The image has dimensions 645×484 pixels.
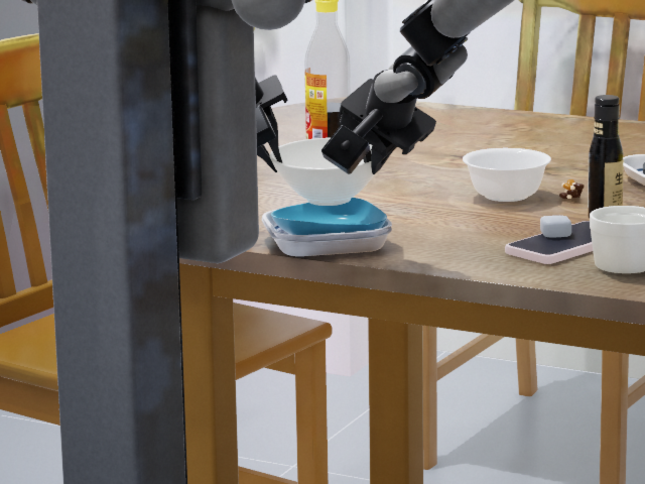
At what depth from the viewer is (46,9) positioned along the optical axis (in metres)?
2.220

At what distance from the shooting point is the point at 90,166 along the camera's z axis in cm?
224.4

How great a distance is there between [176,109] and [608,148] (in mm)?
664

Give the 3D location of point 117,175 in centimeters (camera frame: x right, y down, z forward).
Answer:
(-21.3, -6.8, 223.0)

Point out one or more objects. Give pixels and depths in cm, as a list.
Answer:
- dark sauce bottle (608, 180): 273.9 cm
- phone (548, 245): 262.6 cm
- blue white patterned plate (328, 245): 262.3 cm
- white bowl (499, 177): 283.7 cm

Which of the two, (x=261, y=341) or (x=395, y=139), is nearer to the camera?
(x=395, y=139)

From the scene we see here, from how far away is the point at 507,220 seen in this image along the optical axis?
2.782 metres

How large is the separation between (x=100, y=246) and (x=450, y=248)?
55.9 centimetres

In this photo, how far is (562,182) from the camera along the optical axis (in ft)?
9.724

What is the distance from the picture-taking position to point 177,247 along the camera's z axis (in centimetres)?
235.3

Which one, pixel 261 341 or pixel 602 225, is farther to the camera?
pixel 261 341

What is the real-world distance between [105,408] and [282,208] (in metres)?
0.503

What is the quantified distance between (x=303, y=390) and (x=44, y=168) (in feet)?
1.760

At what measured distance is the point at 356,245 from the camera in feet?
8.632

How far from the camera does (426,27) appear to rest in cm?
241.9

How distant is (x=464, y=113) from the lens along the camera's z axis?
3.381 m

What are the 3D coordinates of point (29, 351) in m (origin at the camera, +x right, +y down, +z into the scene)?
(-0.434, 0.162, 3.189)

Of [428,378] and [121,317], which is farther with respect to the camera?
[428,378]
